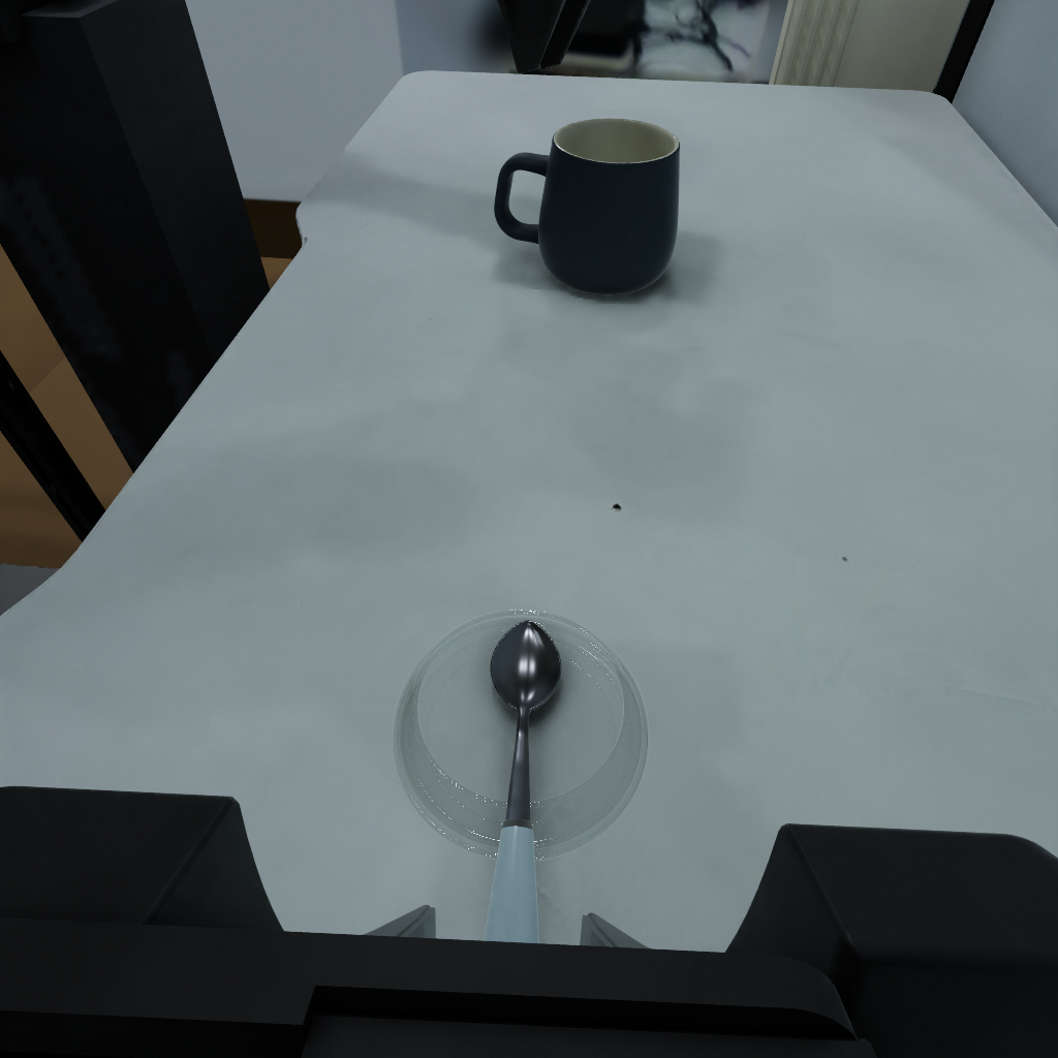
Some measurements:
The cup at (x=611, y=201) is roughly 5 inches across.
Seen from the camera, the cup at (x=611, y=201) lies at a depth of 16 inches.
In this image, the depth of the spoon is roughly 10 inches.
